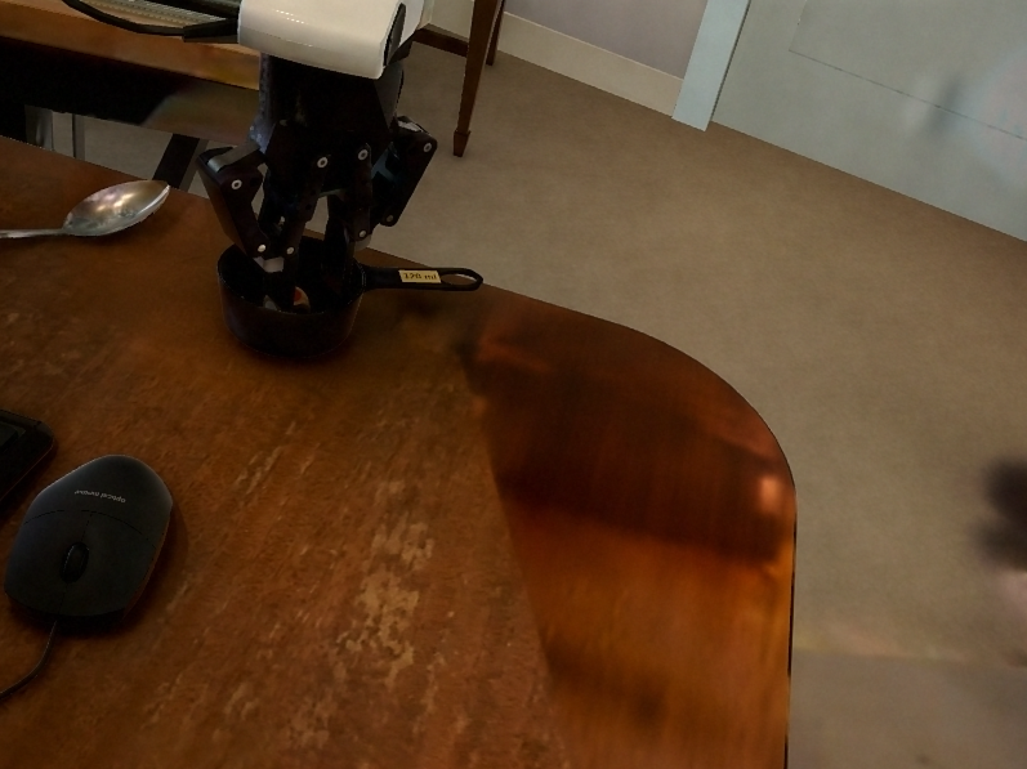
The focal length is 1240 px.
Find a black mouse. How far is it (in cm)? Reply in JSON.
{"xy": [102, 526], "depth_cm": 57.3}
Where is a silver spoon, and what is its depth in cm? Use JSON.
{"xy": [133, 202], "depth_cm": 79.7}
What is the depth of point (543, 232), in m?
2.329
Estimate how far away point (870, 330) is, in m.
2.375
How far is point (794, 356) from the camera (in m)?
2.242
